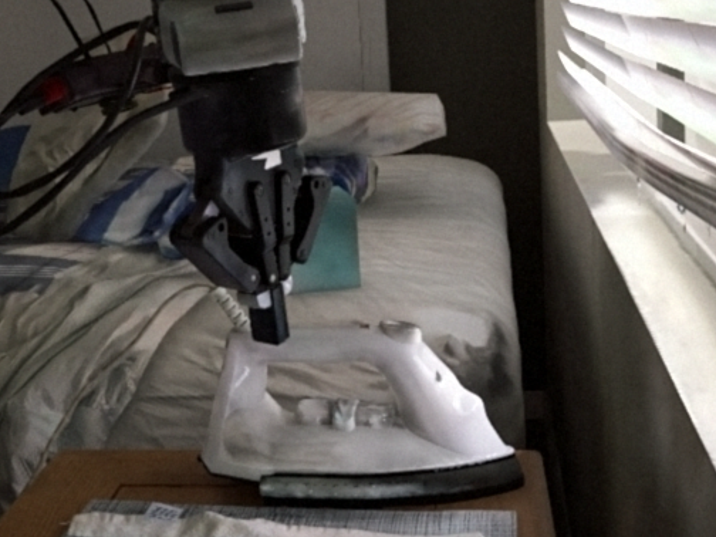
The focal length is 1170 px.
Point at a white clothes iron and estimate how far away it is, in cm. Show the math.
Location: (431, 446)
Endpoints: (214, 394), (484, 411)
Size in the image = √((484 - 214)² + (411 - 394)²) = 271 px
True size ≈ 20.6 cm
Distance from the camera = focal length · true size / size in the image = 1170 · 20.6 / 271 = 88.9 cm
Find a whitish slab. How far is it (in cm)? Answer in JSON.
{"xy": [404, 122], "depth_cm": 177.2}
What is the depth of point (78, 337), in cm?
132.7
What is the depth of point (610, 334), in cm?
119.5
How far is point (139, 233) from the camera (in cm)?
163.9
